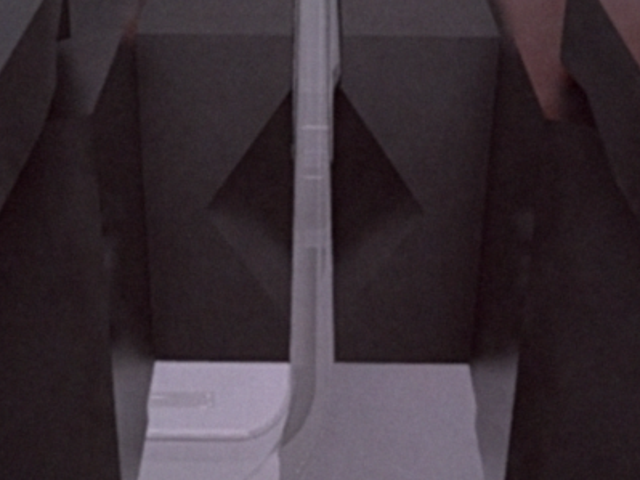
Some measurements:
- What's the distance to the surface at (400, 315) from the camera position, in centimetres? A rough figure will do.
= 7
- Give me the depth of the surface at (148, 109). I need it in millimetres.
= 60
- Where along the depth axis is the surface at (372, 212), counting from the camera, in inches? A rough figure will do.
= 3
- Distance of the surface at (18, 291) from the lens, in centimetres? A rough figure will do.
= 5
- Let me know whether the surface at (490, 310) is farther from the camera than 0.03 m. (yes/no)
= yes
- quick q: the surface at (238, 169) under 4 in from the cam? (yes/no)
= yes
